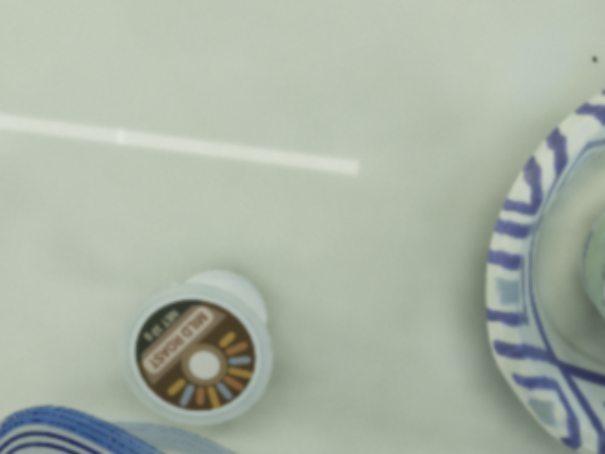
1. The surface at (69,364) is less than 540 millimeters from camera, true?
yes
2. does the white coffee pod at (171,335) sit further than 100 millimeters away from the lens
yes
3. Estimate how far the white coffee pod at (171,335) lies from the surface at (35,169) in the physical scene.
It's about 89 millimeters.
